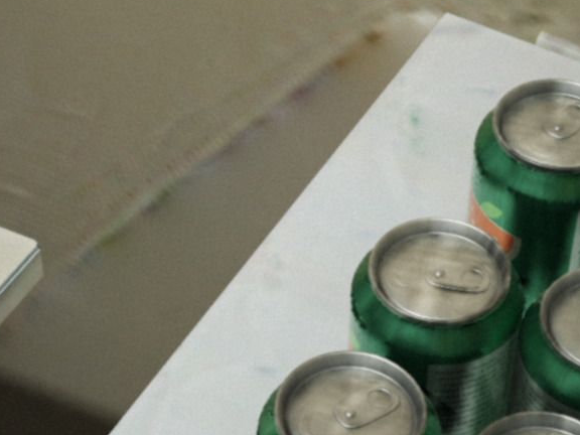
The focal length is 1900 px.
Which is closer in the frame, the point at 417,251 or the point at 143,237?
the point at 417,251

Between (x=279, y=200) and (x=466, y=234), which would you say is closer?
(x=466, y=234)

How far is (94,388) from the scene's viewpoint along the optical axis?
1.638 meters

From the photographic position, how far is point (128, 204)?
4.675 ft

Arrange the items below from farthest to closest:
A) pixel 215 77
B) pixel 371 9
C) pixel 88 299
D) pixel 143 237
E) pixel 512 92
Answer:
pixel 88 299
pixel 143 237
pixel 215 77
pixel 371 9
pixel 512 92

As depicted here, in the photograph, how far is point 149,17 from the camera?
126.5cm

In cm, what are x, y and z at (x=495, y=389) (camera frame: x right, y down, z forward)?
(7.9, 6.6, 73.2)

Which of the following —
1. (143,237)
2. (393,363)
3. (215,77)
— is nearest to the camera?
(393,363)

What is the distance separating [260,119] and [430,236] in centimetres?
54.8

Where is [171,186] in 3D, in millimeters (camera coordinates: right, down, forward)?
(-86, -22, 1379)

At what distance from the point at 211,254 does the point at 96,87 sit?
156 mm

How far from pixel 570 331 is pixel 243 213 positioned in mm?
668

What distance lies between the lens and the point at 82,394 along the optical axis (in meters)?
1.657

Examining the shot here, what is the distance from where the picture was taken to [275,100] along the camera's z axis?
1251 mm

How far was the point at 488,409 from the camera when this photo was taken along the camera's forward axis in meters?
0.739

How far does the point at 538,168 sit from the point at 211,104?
0.556 m

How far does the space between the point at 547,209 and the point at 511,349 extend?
0.069 metres

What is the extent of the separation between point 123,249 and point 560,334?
80.1 centimetres

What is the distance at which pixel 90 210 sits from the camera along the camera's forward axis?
4.785 feet

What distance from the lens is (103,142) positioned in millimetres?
1389

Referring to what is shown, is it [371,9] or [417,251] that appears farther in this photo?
[371,9]

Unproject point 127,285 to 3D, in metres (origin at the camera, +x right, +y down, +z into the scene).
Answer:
(-0.128, 0.054, 1.500)

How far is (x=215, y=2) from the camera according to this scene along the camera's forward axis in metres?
1.219
